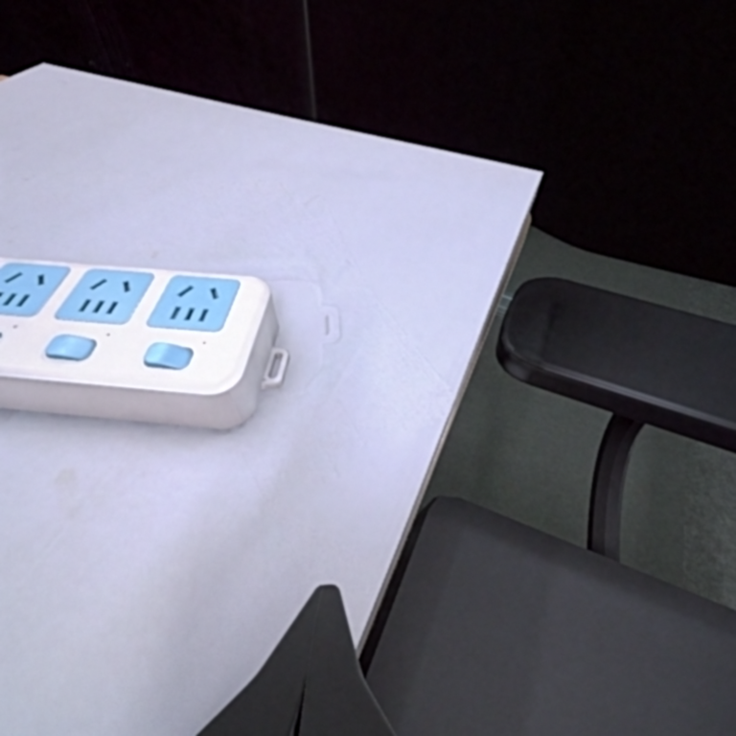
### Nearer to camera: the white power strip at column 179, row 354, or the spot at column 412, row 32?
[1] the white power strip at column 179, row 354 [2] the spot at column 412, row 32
1

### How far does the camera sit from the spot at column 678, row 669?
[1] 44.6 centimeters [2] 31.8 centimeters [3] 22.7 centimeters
2

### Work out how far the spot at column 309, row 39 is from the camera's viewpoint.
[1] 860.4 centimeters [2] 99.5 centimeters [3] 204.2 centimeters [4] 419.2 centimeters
2

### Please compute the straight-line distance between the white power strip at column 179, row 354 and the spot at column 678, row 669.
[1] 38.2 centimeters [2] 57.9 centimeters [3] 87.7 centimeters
1

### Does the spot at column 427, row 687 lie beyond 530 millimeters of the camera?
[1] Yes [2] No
2

